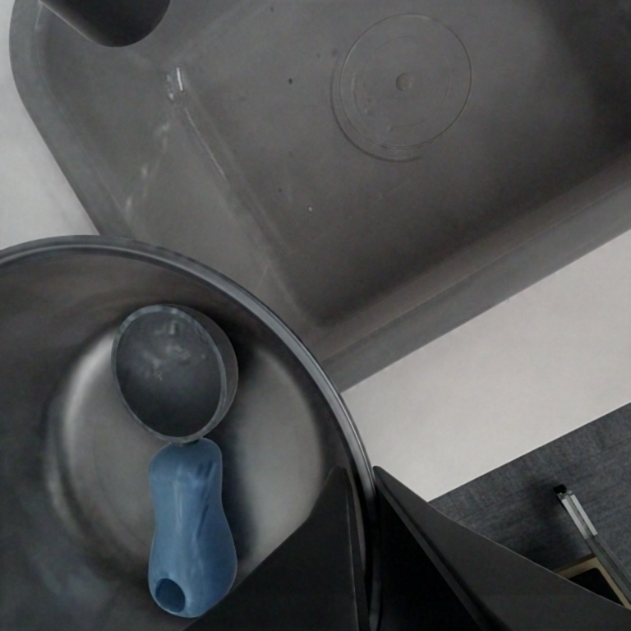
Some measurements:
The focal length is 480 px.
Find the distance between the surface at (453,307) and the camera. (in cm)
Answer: It's 14.8 centimetres away.
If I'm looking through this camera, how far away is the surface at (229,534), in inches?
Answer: Estimated at 5.2 inches.
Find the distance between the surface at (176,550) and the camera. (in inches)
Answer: Roughly 4.8 inches from the viewpoint.
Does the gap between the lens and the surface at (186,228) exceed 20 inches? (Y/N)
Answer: N
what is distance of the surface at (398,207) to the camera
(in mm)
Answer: 217 millimetres, roughly.
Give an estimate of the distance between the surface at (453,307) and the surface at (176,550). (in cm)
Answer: Roughly 10.3 centimetres in a straight line.
